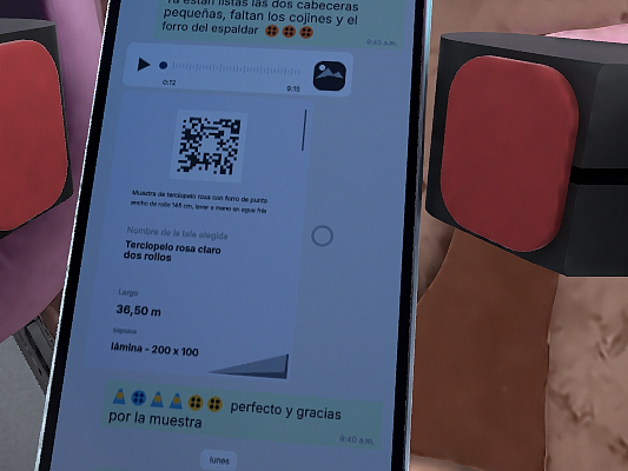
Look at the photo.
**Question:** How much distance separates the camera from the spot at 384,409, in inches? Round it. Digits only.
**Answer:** 6

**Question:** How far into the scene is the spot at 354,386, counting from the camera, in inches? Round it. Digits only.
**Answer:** 6

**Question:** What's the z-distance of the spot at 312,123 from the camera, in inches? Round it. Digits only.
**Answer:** 6

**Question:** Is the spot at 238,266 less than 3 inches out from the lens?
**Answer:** No

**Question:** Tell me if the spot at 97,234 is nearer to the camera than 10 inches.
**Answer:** Yes

